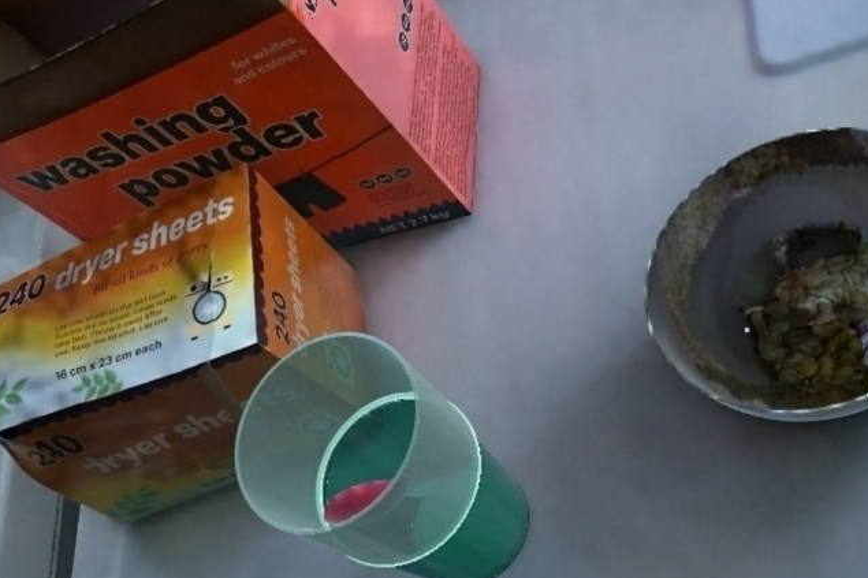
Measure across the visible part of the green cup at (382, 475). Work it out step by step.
Real span: about 8.0 cm
Endpoints: (318, 544), (450, 403)
Span in the image = sqrt((450 - 318)^2 + (544 - 403)^2) = 193 px
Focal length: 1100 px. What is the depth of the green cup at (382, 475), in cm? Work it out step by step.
Distance = focal length * real span / span in the image = 1100 * 8.0 / 193 = 45.6 cm
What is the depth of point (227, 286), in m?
0.521
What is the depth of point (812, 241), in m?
0.483
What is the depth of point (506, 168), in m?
0.607
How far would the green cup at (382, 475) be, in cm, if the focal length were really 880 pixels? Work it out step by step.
Distance = focal length * real span / span in the image = 880 * 8.0 / 193 = 36.5 cm
